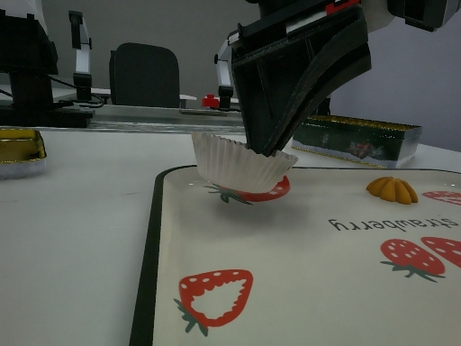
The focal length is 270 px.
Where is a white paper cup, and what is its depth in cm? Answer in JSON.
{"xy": [244, 166], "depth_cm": 16.1}
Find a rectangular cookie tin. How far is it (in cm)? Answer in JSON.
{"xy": [357, 140], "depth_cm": 40.2}
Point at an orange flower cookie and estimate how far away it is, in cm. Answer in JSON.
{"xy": [391, 191], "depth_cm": 24.7}
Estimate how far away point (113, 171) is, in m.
0.281
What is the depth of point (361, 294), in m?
0.126
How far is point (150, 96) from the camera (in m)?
1.988
